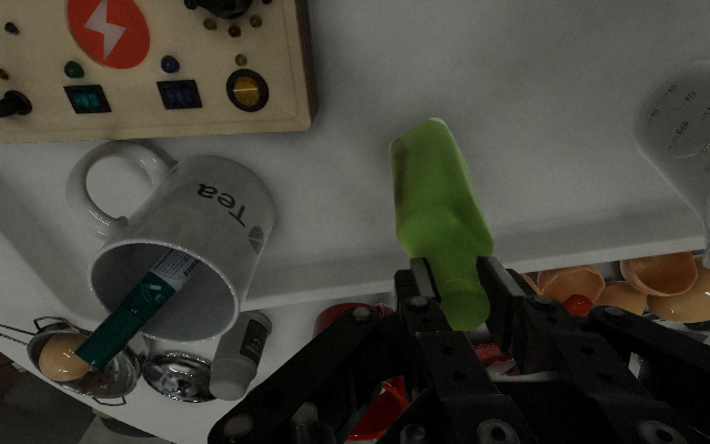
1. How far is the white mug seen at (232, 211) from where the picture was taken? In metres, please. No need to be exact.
approximately 0.24m
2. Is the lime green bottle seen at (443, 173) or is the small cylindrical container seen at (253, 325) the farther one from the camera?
the small cylindrical container
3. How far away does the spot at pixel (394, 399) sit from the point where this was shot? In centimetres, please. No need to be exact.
approximately 33cm
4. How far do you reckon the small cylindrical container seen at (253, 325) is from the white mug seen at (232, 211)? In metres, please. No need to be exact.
approximately 0.16m
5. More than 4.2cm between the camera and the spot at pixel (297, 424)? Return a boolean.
true
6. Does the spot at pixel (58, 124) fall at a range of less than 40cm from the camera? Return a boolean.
true
